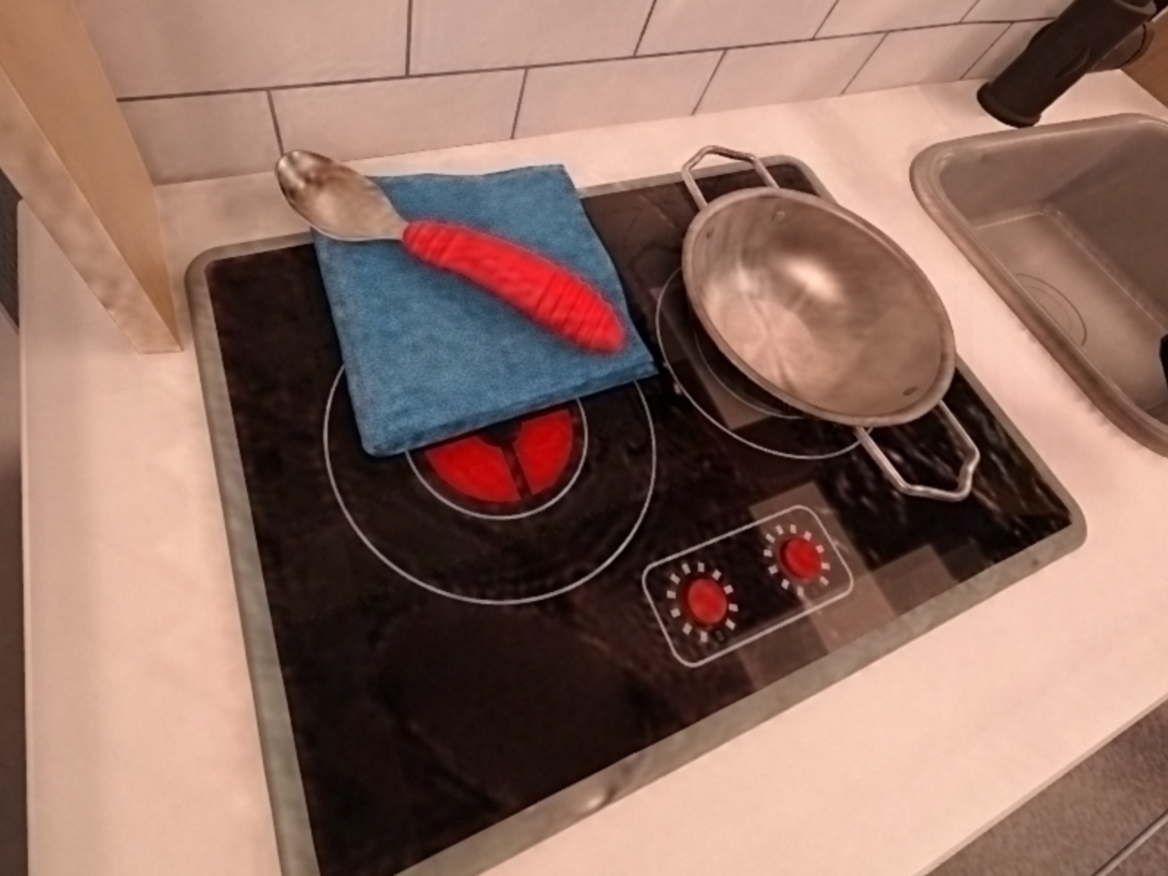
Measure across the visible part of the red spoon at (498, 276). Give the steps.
Actual size ≈ 13.2 cm
Endpoints: (274, 170), (624, 336)
Apparent size = √((624 - 274)² + (336 - 170)²) = 387 px
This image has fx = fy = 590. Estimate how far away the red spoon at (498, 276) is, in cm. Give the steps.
Depth = focal length · actual size / apparent size = 590 · 13.2 / 387 = 20.1 cm
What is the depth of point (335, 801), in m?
0.136
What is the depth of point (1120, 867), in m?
0.744
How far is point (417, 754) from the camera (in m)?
0.143
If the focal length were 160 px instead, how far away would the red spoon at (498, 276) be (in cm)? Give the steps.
Depth = focal length · actual size / apparent size = 160 · 13.2 / 387 = 5.5 cm
